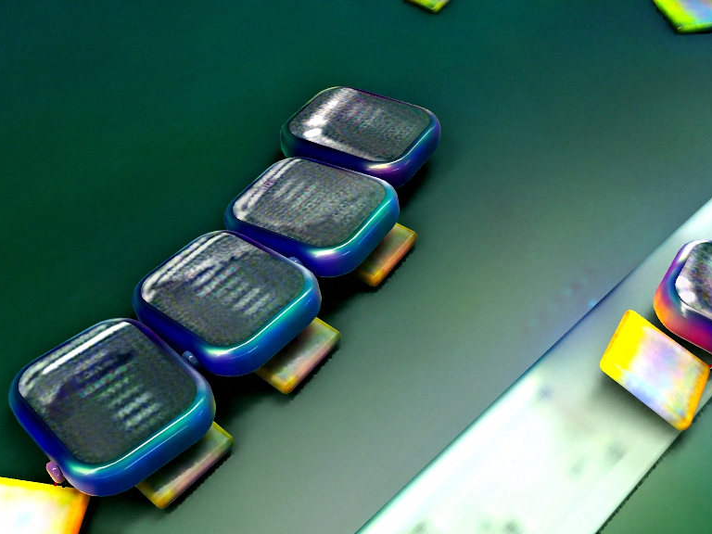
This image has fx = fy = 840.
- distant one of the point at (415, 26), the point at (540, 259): the point at (415, 26)
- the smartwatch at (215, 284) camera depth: 0.247 m
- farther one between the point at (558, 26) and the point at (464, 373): the point at (558, 26)
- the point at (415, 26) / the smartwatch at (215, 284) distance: 0.165 m
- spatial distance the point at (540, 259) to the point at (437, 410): 0.069 m
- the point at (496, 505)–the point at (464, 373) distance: 0.043 m
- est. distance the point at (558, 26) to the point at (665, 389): 0.186 m
